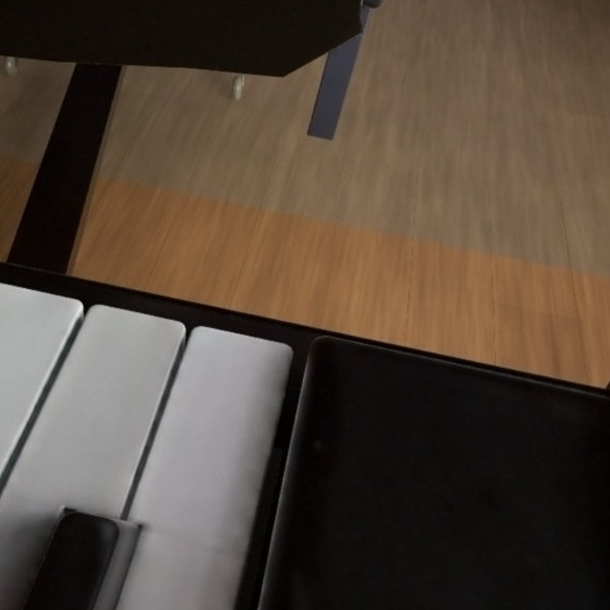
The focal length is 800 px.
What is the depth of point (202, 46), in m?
0.450
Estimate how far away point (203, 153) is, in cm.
152.7
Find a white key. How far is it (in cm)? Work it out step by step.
Location: (182, 480)
Edge pixels: (129, 504), (254, 532)
Size in pixels = √((254 − 129)² + (532 − 504)²) = 128 px
Physical size ≈ 2.3 cm
Distance from the camera = focal length × physical size ÷ size in pixels = 800 × 2.3 ÷ 128 = 14.4 cm
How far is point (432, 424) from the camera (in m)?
0.149
